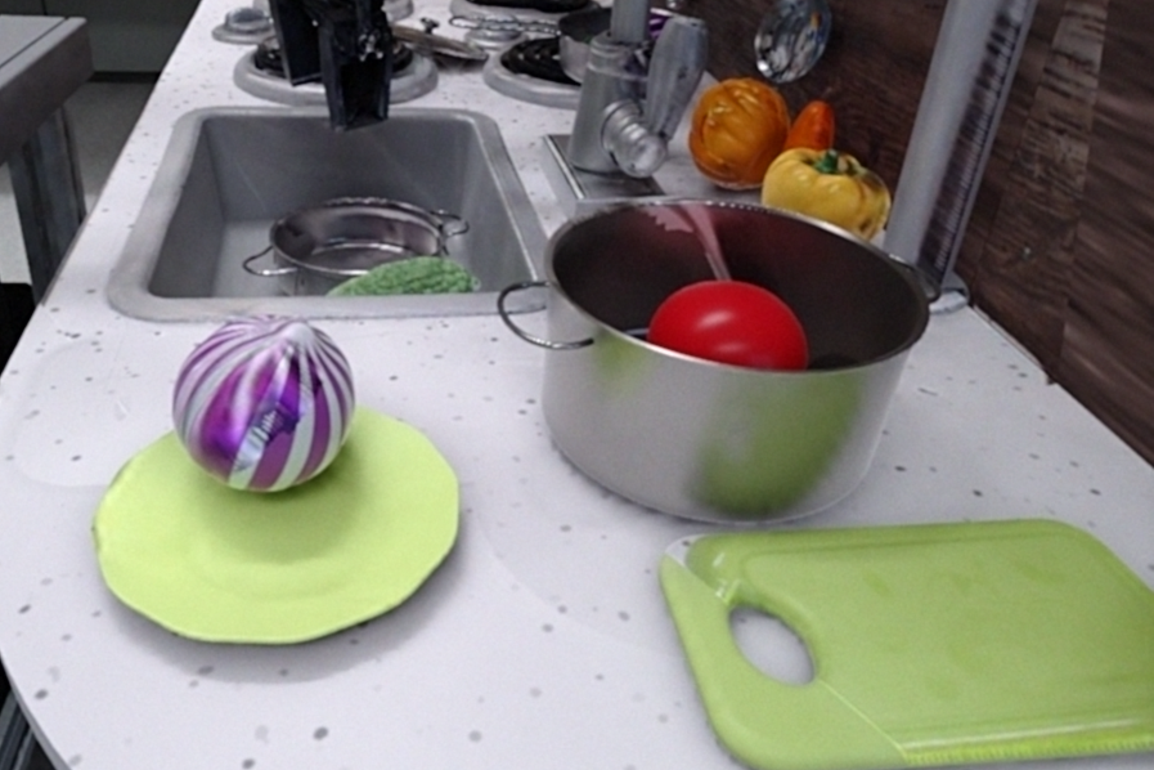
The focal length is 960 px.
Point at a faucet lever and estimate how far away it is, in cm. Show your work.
Position in the image: (664, 101)
Edges: (658, 133), (691, 18)
Apparent size = √((691 − 658)² + (133 − 18)²) = 120 px
Actual size ≈ 5.0 cm
Depth = focal length × actual size / apparent size = 960 × 5.0 / 120 = 40.0 cm
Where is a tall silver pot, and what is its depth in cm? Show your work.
Position in the image: (735, 447)
Edges: (539, 280), (883, 426)
Apparent size = √((883 − 539)² + (426 − 280)²) = 374 px
Actual size ≈ 10.7 cm
Depth = focal length × actual size / apparent size = 960 × 10.7 / 374 = 27.5 cm
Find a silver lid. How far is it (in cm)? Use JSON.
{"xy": [431, 41], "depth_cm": 65.2}
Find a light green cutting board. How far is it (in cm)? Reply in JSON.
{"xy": [905, 650], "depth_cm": 23.3}
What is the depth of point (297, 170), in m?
0.575
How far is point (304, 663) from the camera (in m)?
0.231
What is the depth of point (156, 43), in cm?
219.8
